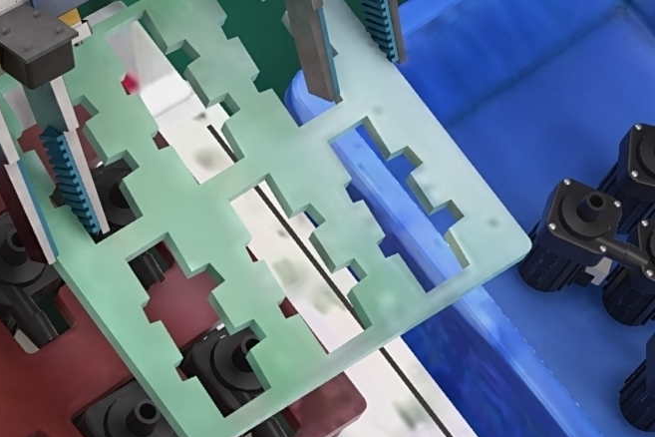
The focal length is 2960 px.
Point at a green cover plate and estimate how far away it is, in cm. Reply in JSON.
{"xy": [278, 368], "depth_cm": 128.8}
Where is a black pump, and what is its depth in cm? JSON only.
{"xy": [557, 236], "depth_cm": 164.7}
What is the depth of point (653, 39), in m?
1.798
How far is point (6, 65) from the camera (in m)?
1.228
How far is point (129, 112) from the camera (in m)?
1.322
